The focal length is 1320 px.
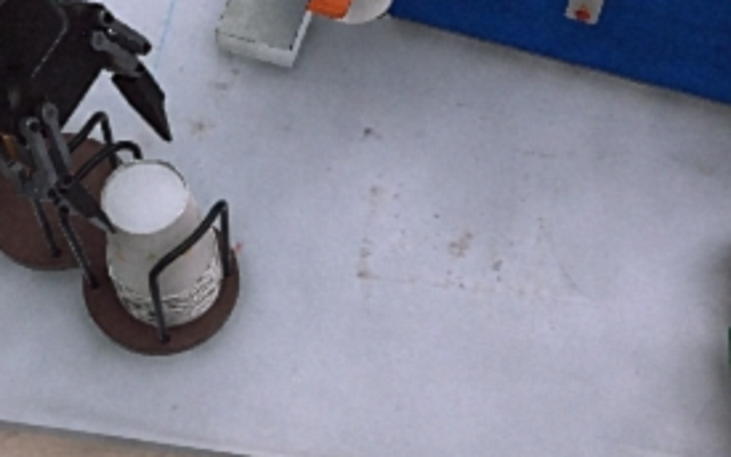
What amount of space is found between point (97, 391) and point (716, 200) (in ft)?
1.545

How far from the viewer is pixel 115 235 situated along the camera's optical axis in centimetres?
82.4

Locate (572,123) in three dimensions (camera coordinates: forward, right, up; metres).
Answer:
(1.010, 0.160, 0.081)

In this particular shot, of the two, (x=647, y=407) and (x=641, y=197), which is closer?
(x=647, y=407)

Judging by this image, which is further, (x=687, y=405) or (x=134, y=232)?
(x=687, y=405)

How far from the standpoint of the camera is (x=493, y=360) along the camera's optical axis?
3.027 feet

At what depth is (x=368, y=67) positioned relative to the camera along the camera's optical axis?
3.369 ft

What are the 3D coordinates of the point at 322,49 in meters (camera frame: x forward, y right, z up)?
(1.034, -0.033, 0.141)

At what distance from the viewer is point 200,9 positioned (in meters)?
1.047

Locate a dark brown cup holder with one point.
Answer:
(17, 229)

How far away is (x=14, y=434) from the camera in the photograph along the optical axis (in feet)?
2.997

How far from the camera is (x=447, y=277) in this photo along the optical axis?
95.0 cm

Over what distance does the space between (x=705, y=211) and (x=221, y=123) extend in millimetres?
370

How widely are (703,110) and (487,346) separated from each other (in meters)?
0.267

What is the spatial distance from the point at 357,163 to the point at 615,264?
20.5cm

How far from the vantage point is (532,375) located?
3.013ft

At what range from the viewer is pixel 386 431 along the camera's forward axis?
0.898 m
